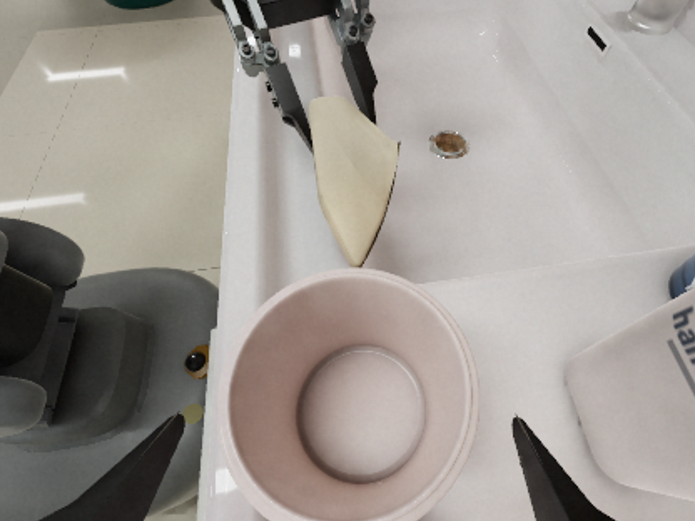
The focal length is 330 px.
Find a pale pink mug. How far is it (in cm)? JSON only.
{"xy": [355, 356], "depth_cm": 19.2}
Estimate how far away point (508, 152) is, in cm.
47.9
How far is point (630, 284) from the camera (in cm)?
22.3
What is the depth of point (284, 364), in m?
0.147
